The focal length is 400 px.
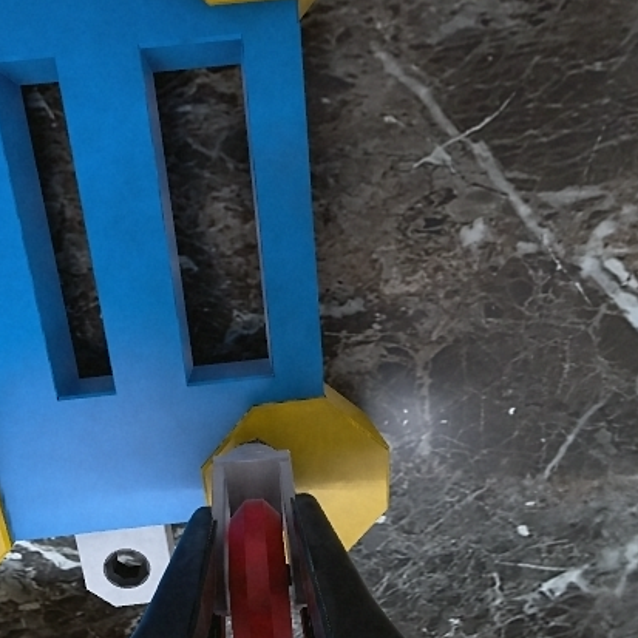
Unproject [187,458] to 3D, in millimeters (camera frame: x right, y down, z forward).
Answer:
(-39, 40, 112)

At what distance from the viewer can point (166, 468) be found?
11.1 centimetres

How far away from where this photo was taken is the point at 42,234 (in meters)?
0.100

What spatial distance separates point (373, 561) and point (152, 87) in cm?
17.4

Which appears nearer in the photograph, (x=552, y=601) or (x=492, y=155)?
(x=492, y=155)

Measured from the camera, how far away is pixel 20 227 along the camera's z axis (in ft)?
0.295

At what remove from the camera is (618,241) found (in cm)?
14.8

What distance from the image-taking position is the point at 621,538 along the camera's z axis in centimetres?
17.6

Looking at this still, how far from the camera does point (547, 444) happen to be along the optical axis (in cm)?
16.0

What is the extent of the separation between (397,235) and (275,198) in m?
0.047

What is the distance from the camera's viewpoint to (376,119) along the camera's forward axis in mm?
124

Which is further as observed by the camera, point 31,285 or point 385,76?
point 385,76

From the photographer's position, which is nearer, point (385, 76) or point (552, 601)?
point (385, 76)

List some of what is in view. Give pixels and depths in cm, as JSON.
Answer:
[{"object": "caster", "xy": [252, 524], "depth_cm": 7.8}]

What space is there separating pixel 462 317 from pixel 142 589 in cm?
13.7

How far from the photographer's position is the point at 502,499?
0.162 metres

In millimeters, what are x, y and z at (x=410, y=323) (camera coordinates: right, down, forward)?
(28, 1, 140)

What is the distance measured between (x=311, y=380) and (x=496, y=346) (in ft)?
0.229
